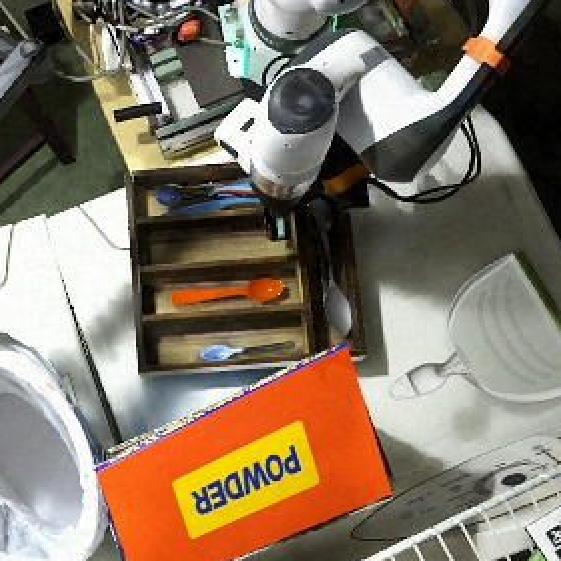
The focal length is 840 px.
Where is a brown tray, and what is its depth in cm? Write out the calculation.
Pixel: (178, 334)
Endpoints: (131, 274), (355, 256)
Size in the image = √((355 − 131)² + (274 − 256)²) = 225 px
True size ≈ 31.0 cm
Depth = focal length × true size ÷ size in the image = 840 × 31.0 ÷ 225 = 115.7 cm
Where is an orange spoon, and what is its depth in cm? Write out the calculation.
Pixel: (270, 290)
Endpoints: (172, 295), (283, 288)
Size in the image = √((283 − 172)² + (295 − 288)²) = 111 px
True size ≈ 15.6 cm
Depth = focal length × true size ÷ size in the image = 840 × 15.6 ÷ 111 = 118.1 cm
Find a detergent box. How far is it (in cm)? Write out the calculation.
Pixel: (204, 492)
Endpoints: (109, 524), (371, 419)
Size in the image = √((371 − 109)² + (524 − 419)²) = 282 px
True size ≈ 28.4 cm
Depth = focal length × true size ÷ size in the image = 840 × 28.4 ÷ 282 = 84.6 cm
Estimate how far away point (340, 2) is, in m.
0.995
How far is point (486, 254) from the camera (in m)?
1.193
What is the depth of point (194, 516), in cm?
84.3
